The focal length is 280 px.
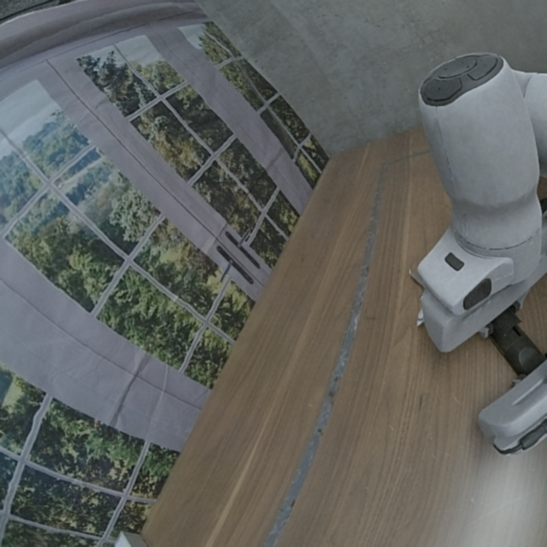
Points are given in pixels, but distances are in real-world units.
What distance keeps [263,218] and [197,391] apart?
0.460m

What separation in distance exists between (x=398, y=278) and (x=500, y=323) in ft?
0.689

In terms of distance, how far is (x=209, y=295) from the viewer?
573 mm

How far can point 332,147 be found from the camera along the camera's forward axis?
1022 millimetres

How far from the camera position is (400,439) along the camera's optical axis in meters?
0.274

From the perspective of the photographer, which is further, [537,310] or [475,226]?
[537,310]

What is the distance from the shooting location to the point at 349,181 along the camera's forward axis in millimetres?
805

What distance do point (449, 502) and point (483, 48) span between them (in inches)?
42.06

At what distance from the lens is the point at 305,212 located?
833mm

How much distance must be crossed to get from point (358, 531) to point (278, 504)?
0.401ft

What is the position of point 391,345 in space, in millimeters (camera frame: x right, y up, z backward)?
(173, -106, -377)

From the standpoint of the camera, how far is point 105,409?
1.205ft

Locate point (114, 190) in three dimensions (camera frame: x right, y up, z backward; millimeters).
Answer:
(-288, 151, -435)

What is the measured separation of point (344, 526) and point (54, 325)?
48.7 cm

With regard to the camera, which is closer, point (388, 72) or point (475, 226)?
point (475, 226)

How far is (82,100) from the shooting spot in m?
0.378

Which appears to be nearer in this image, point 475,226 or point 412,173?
point 475,226

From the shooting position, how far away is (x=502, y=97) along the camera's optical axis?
99mm

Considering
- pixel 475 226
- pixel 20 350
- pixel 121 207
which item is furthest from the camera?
pixel 121 207

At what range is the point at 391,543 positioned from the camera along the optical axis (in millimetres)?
183

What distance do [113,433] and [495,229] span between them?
575 mm

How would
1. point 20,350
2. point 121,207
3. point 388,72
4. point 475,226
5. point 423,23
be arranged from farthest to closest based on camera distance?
1. point 388,72
2. point 423,23
3. point 121,207
4. point 20,350
5. point 475,226

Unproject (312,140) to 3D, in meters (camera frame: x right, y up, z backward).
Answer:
(0.150, 0.511, -0.983)
